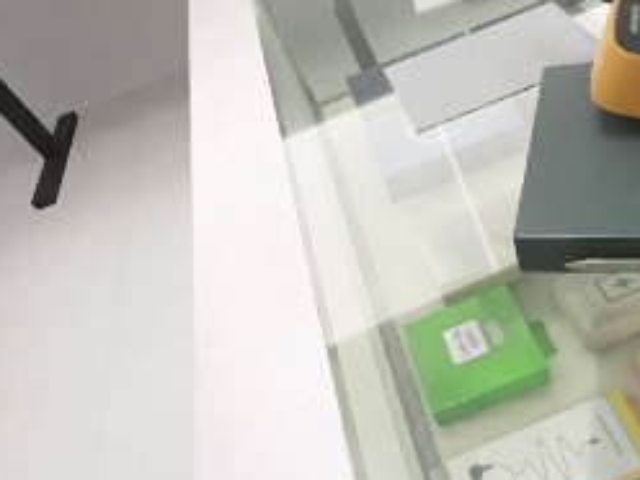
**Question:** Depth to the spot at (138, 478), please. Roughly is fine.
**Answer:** ~131 centimetres.

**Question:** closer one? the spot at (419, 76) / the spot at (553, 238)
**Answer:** The spot at (553, 238).

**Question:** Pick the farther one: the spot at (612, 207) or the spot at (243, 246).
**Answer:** The spot at (243, 246).

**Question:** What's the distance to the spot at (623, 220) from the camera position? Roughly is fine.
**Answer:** ~24 centimetres.

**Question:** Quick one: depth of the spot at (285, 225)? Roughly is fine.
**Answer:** ~38 centimetres.

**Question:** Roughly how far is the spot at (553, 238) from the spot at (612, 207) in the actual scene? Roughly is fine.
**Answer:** ~3 centimetres.

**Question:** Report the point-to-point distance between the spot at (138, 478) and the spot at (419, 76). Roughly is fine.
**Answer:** ~119 centimetres.

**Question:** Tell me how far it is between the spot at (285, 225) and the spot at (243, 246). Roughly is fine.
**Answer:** ~3 centimetres.

